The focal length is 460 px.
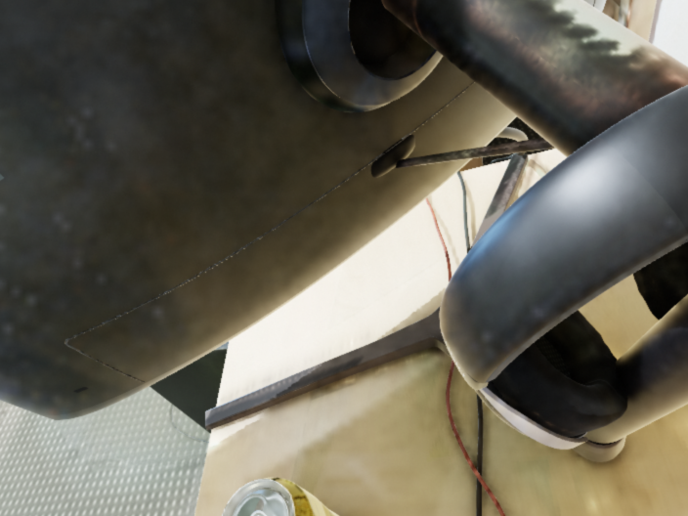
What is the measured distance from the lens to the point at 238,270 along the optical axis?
12.57 inches

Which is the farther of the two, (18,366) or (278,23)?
(18,366)

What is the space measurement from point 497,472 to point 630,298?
21.5 cm

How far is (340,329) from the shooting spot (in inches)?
20.49

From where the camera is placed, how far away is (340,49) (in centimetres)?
23.6

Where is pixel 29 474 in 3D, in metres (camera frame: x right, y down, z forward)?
(-1.032, 0.713, 1.474)

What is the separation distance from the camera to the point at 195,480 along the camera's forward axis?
1288 millimetres

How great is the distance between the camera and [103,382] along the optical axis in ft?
1.160

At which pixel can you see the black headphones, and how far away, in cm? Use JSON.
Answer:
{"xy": [534, 291], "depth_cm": 15.7}

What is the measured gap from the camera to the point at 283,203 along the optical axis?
0.987ft

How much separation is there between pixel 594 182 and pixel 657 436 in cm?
31.2

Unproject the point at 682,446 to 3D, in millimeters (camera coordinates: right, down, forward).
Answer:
(262, 146, 343)

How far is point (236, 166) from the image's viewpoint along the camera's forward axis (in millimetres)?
267

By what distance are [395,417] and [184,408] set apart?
3.243ft

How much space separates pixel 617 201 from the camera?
0.143 meters

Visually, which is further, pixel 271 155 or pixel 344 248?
pixel 344 248

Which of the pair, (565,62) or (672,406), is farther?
(672,406)

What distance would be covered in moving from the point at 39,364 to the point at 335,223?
0.227 metres
